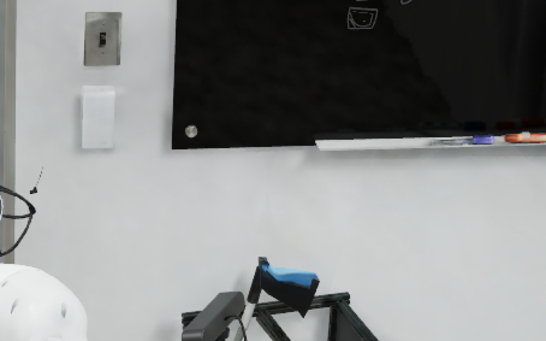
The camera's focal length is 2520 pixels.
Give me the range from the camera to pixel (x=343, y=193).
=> 515 centimeters.
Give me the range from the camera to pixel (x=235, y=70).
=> 497 centimeters.
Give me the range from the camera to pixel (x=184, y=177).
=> 507 centimeters.
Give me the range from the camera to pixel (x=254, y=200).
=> 512 centimeters.
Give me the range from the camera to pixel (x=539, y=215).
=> 526 centimeters.
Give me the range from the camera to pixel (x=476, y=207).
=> 522 centimeters.
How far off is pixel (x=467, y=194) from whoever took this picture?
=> 521 centimeters.
